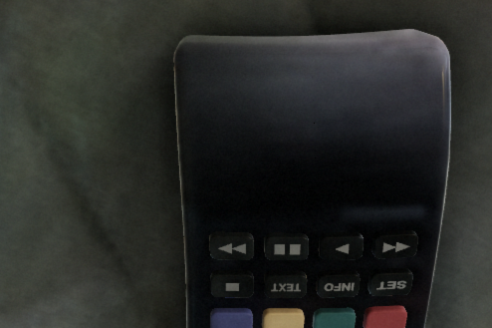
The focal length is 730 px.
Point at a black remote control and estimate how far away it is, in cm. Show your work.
Pixel: (244, 300)
Edge pixels: (186, 291), (432, 285)
Span in pixels = √((432 - 186)² + (291 - 285)²) = 246 px
Real span ≈ 4.2 cm
Distance from the camera = focal length · real span / span in pixels = 730 · 4.2 / 246 = 12.5 cm
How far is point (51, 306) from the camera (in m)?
0.156
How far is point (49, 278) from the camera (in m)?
0.152
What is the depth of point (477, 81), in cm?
13.5
